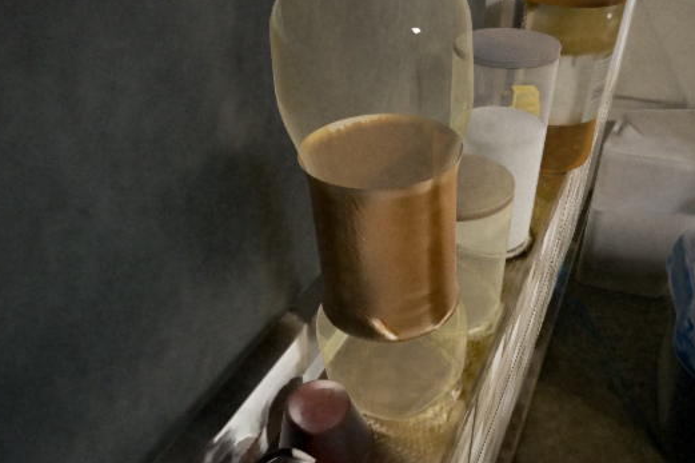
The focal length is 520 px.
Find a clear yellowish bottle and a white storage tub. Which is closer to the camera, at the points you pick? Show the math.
Clear yellowish bottle: at (400, 19), depth ≈ 13.3 cm
White storage tub: at (660, 154), depth ≈ 74.3 cm
Depths: 13.3 < 74.3
Closer to the camera: clear yellowish bottle
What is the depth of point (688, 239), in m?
0.625
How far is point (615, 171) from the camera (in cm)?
75.6
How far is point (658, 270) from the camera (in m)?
0.842
